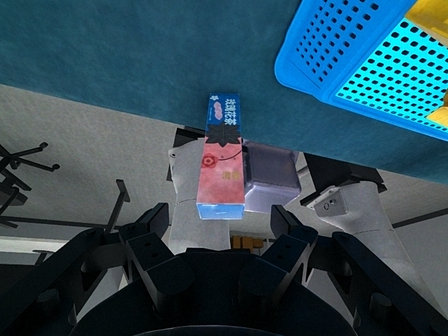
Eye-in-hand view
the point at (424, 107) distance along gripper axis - 8 centimetres
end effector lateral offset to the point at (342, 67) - right 13 centimetres
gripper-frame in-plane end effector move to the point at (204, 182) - left 2 centimetres / up 1 centimetre
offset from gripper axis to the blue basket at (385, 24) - right 14 centimetres / up 16 centimetres
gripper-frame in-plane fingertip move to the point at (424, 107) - right 25 centimetres / up 10 centimetres
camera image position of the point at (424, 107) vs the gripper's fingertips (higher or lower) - higher
